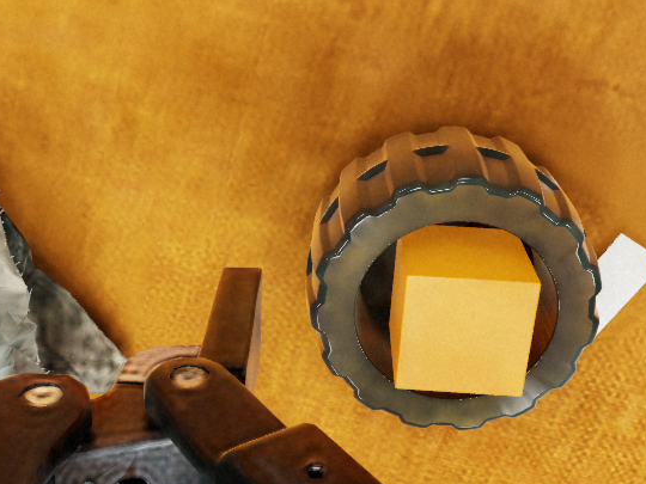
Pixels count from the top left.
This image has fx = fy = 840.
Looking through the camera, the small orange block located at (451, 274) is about 15.7 centimeters away.
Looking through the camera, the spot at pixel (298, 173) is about 18.9 centimeters away.
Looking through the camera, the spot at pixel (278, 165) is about 18.9 centimeters away.
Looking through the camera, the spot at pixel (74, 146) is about 18.8 centimeters away.
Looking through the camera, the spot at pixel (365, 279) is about 18.5 centimeters away.
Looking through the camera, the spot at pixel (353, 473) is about 8.9 centimeters away.
